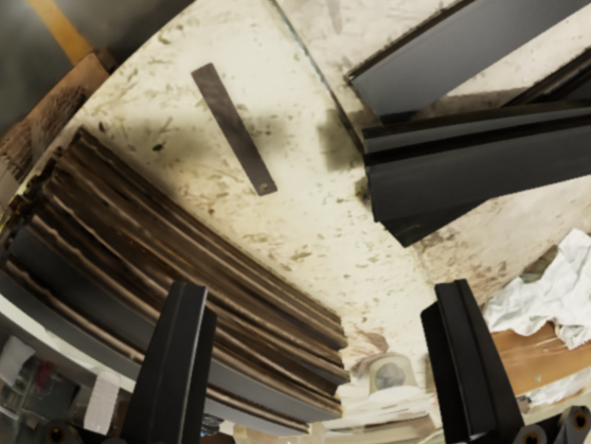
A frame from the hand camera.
Centering the tool tip on the flat dark strip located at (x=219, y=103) calls for a sideways translation of 7.1 cm left.
The side offset from the fingertips to the black board located at (x=481, y=175) works out to 11.5 cm right.
The flat dark strip appears at a camera distance of 24.8 cm.
In this image, point (x=325, y=112) sits on the gripper's right.
Moving straight along its axis, the tool tip reaches the level of the black board located at (x=481, y=175) after 8.8 cm.
The approach-axis offset between the TCP and point (x=325, y=112) is 16.5 cm.
